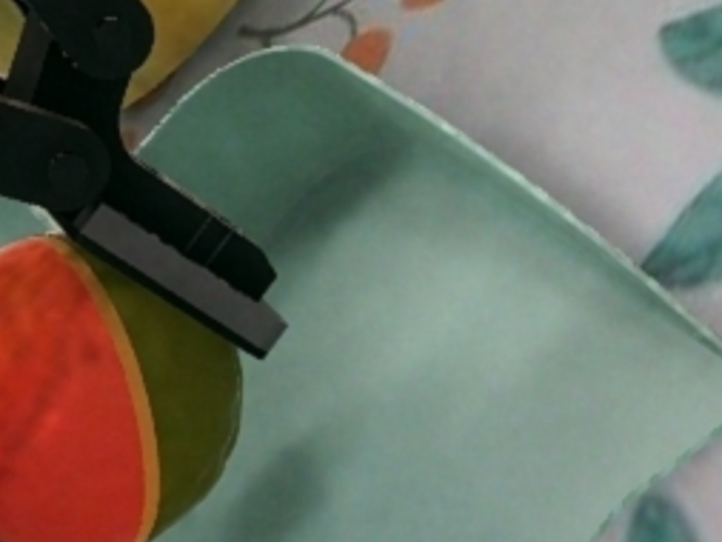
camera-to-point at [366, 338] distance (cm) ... 27
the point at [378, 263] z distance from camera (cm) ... 28
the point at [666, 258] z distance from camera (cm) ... 23
